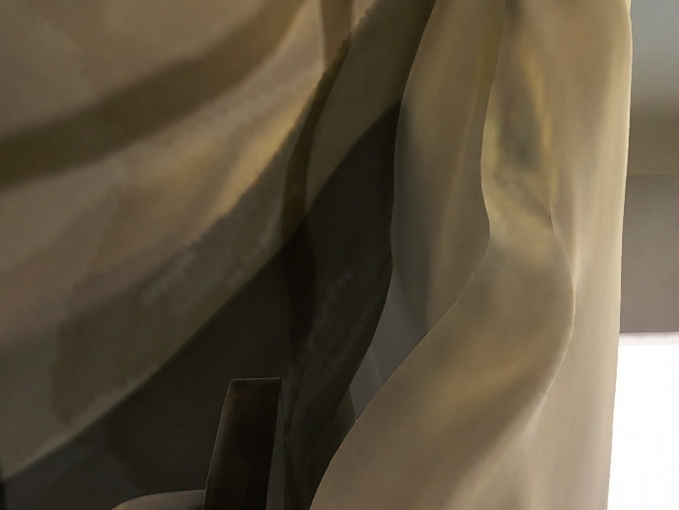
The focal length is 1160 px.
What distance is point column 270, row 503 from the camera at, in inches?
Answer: Point column 270, row 503 sits about 5.1 inches away.
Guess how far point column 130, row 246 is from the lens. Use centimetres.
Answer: Approximately 18.4 centimetres.
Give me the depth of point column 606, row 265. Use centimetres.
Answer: Point column 606, row 265 sits about 27.0 centimetres away.
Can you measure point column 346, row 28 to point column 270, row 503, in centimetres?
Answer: Just about 10.3 centimetres.
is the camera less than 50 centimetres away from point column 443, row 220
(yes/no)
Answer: yes
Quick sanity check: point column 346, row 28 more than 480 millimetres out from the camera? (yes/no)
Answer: no
